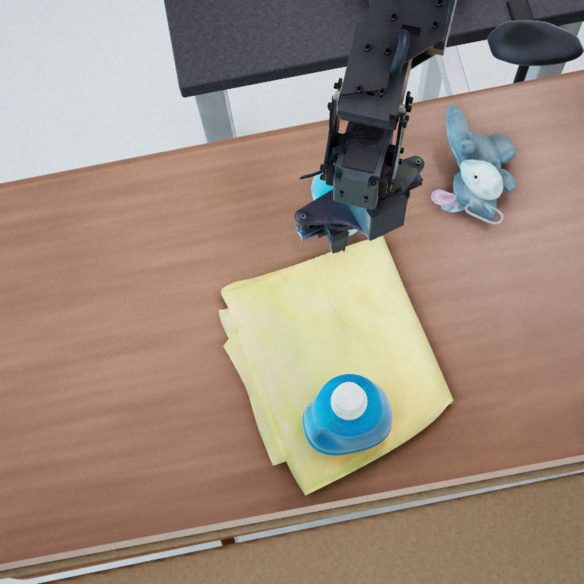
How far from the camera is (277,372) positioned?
2.560ft

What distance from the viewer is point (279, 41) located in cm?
88.9

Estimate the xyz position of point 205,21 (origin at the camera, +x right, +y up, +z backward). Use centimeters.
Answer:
(-8.3, 25.9, -90.0)

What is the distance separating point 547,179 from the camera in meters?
0.836

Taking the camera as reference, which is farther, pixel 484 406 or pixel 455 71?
pixel 455 71

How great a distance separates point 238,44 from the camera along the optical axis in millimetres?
890

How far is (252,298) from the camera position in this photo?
0.804m

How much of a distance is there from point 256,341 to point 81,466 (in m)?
0.176

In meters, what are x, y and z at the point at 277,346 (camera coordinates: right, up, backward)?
(-0.012, -0.045, -0.787)

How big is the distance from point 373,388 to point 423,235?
0.195 metres

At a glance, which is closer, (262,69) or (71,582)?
(71,582)

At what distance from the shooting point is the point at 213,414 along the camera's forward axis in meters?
0.780

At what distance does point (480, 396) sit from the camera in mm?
775

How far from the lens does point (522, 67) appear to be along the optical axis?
90.1 cm

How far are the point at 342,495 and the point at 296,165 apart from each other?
0.297 metres

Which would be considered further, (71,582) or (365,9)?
(365,9)

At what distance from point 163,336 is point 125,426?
0.269 feet
